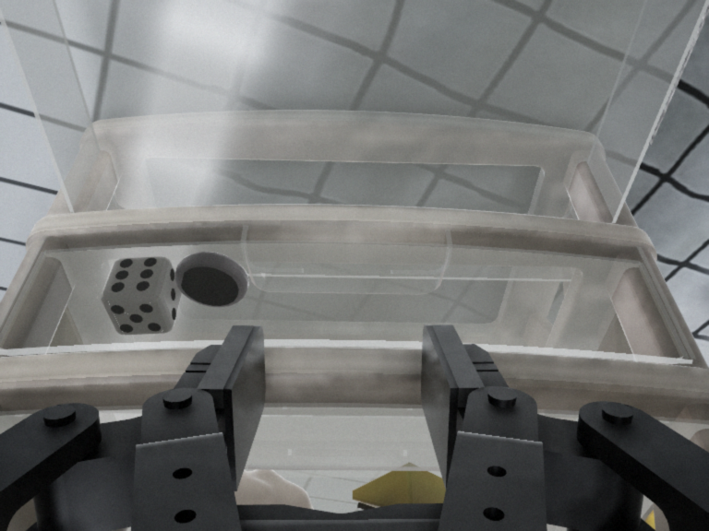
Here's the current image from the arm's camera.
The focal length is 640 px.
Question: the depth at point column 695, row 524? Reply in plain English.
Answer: I'd say 0.085 metres.

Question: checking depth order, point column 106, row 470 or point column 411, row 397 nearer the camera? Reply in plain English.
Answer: That would be point column 106, row 470.

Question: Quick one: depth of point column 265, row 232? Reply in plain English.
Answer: Somewhere near 0.208 metres.

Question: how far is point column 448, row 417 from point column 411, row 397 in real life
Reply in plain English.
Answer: 0.047 metres or so.

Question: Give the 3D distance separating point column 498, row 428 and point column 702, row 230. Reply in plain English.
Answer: 0.249 metres

